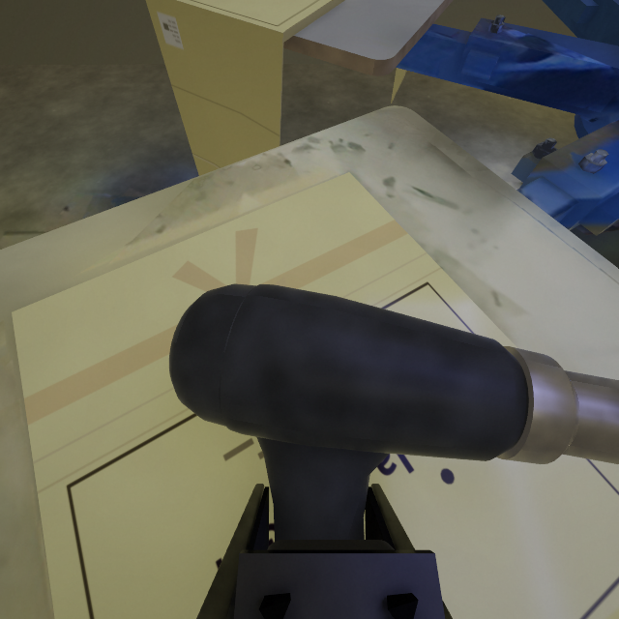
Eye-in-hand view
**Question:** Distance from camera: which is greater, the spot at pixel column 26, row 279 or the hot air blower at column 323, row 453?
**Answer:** spot at pixel column 26, row 279

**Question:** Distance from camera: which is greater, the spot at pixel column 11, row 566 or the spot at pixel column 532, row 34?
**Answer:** spot at pixel column 532, row 34

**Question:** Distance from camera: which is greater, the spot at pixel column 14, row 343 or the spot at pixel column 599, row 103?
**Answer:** spot at pixel column 599, row 103

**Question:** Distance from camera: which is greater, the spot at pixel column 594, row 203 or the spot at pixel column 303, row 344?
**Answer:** spot at pixel column 594, row 203

